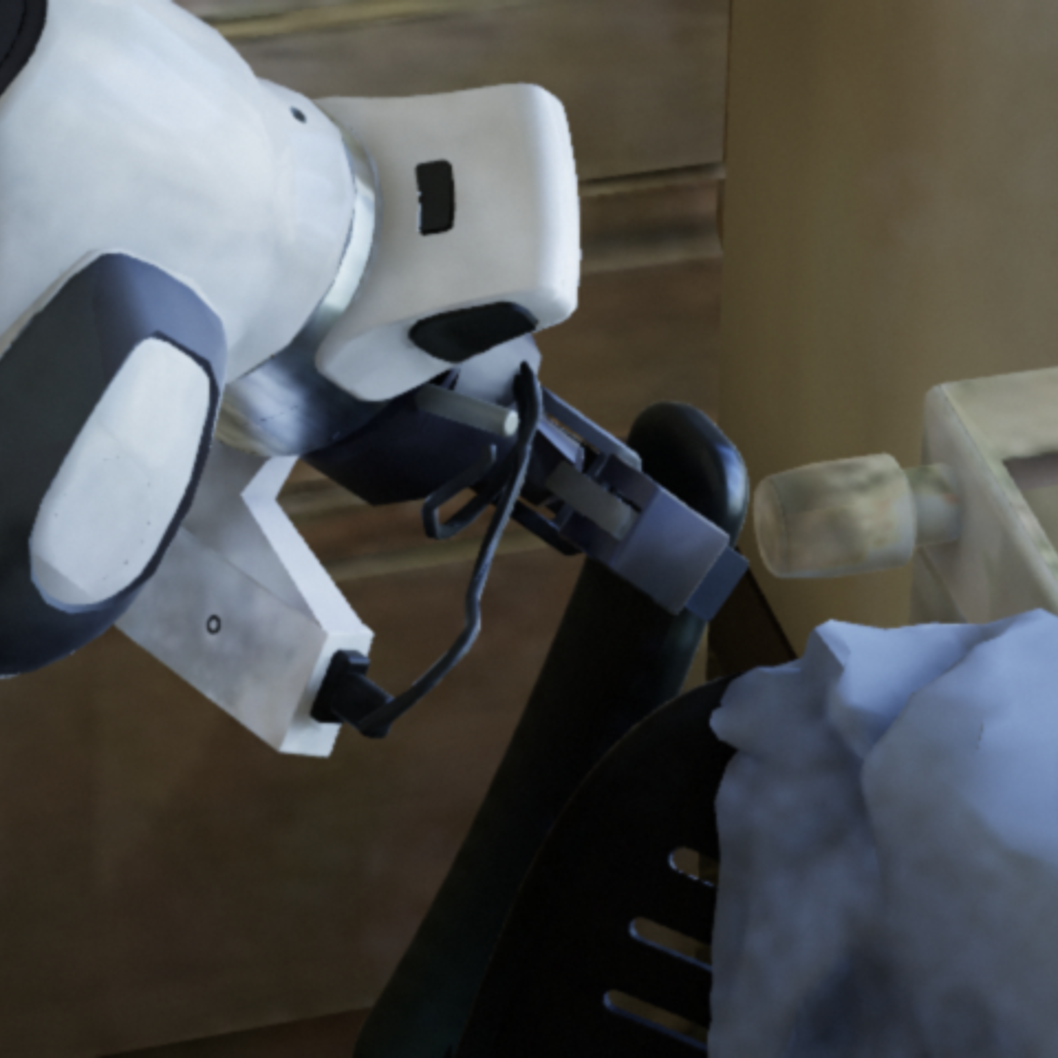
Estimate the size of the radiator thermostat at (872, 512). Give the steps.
Real size ≈ 7.8 cm
Opposite edges: (756, 530), (960, 500)
Apparent size = √((960 − 756)² + (530 − 500)²) = 206 px
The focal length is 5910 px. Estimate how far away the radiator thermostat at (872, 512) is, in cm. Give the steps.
Distance from the camera = focal length × real size / apparent size = 5910 × 7.8 / 206 = 223.8 cm
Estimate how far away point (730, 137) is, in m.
2.948
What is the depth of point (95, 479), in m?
1.461
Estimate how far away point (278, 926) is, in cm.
270.9
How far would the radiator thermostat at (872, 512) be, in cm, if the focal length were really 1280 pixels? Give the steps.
Distance from the camera = focal length × real size / apparent size = 1280 × 7.8 / 206 = 48.5 cm
